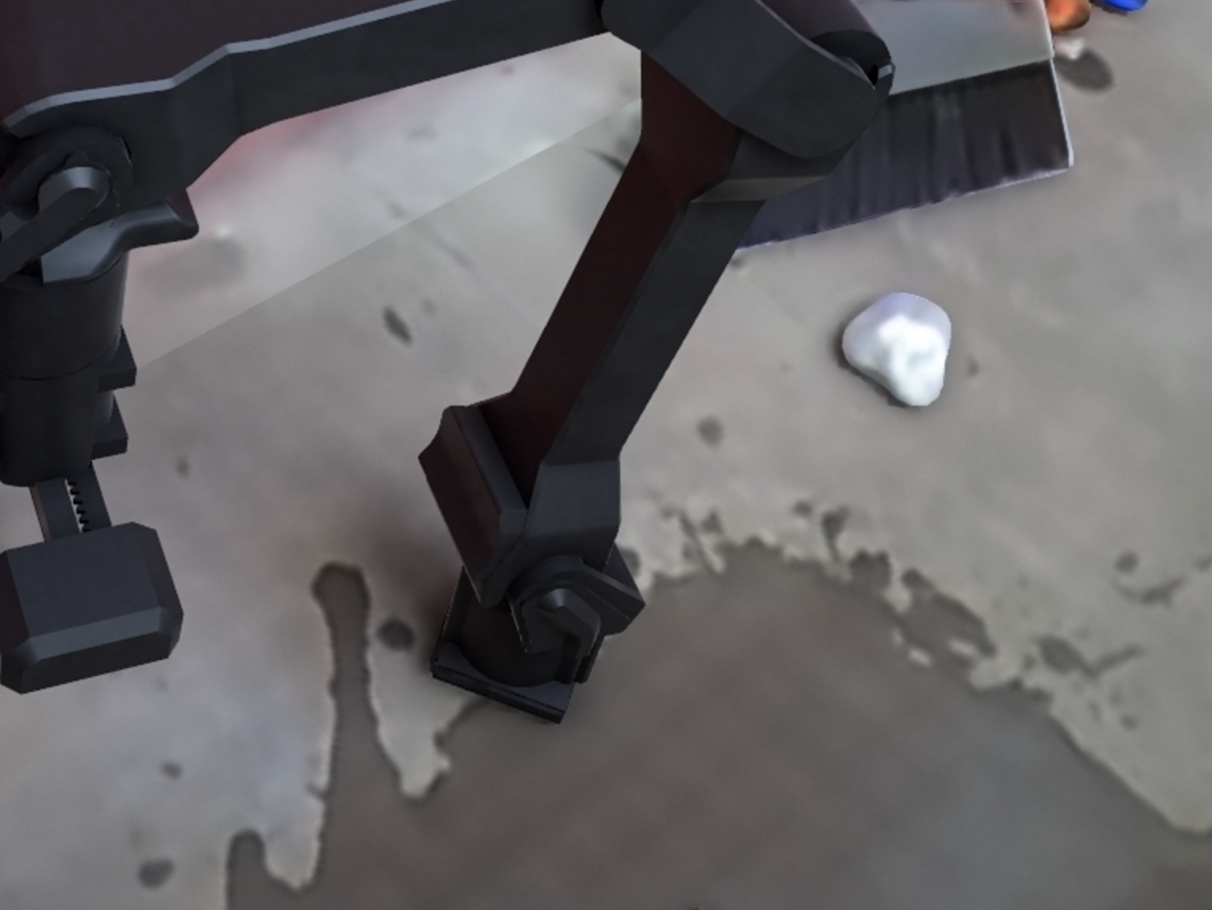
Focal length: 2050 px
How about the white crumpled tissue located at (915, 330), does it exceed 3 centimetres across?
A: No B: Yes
B
